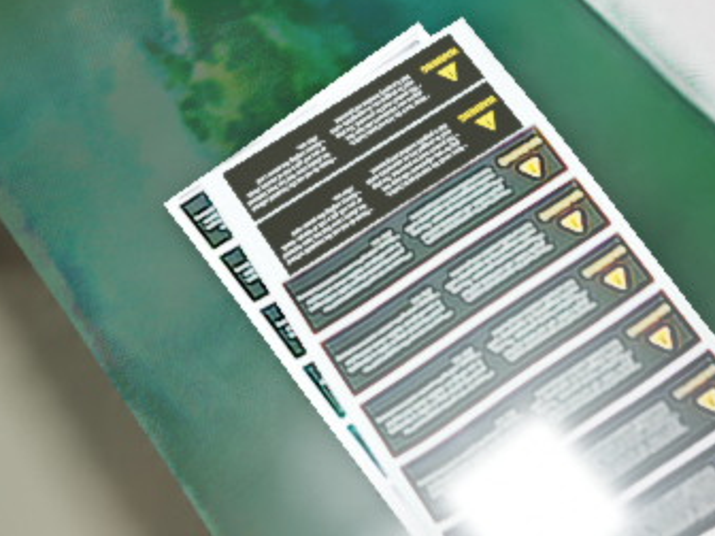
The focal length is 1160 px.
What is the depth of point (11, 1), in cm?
50.2
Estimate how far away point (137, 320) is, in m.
0.446
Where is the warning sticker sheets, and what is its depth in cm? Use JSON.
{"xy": [401, 164], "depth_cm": 45.3}
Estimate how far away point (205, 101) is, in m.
0.478
